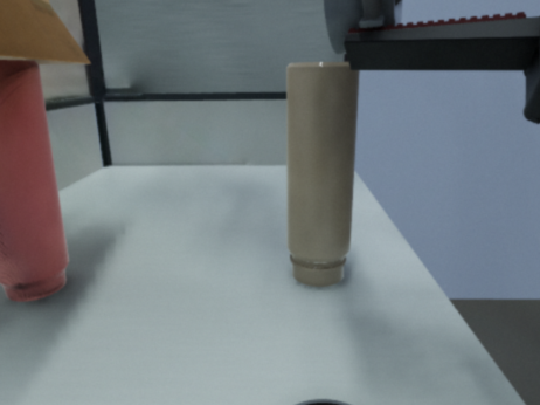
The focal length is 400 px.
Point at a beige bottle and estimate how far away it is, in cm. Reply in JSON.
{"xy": [315, 244], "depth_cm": 33.4}
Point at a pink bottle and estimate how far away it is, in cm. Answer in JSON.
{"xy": [23, 177], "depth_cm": 30.5}
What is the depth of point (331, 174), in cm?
31.6
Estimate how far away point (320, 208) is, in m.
0.324
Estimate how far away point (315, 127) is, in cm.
30.5
